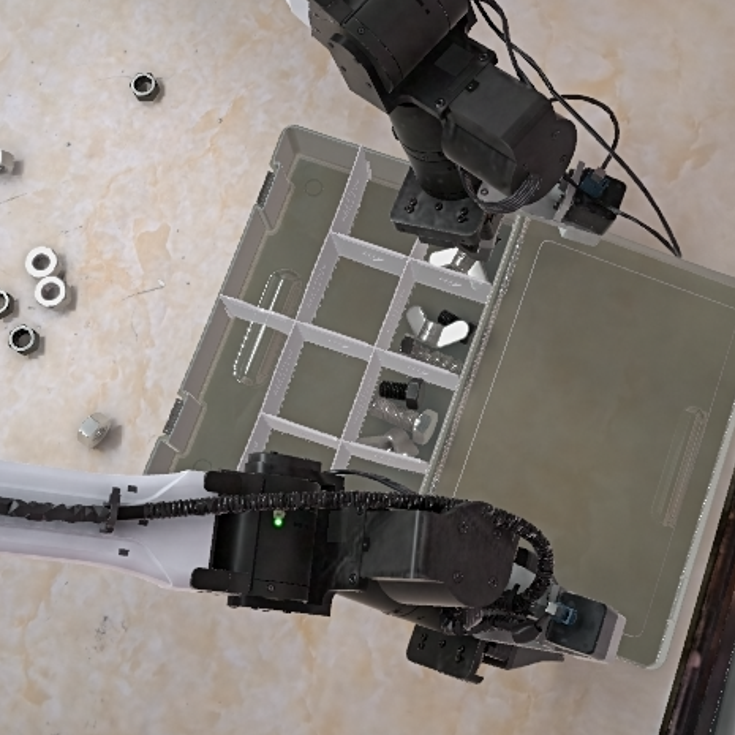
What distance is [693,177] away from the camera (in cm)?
101.6

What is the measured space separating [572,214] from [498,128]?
0.447 ft

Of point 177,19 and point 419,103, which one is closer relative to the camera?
point 419,103

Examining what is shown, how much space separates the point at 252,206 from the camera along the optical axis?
103.7 cm

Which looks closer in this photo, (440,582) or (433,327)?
(440,582)

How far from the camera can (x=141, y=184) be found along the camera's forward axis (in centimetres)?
104.9

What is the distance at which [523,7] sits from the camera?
106.0cm

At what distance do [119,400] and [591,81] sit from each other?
1.495ft

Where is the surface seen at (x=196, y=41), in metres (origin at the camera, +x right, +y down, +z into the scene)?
(-0.142, -0.270, 1.074)

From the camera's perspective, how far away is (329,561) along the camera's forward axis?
2.446ft

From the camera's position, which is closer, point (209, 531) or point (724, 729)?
point (209, 531)

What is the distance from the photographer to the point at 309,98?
1055mm

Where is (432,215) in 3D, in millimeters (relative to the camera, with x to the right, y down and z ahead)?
(44, -102, 870)

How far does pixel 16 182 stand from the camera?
105.7 cm

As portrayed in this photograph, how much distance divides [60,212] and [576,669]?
0.54m

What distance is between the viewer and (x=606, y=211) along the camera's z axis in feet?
2.76

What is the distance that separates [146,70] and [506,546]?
1.819 ft

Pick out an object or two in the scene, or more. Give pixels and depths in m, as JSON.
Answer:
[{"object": "silver screw", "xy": [418, 424], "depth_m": 0.959}]
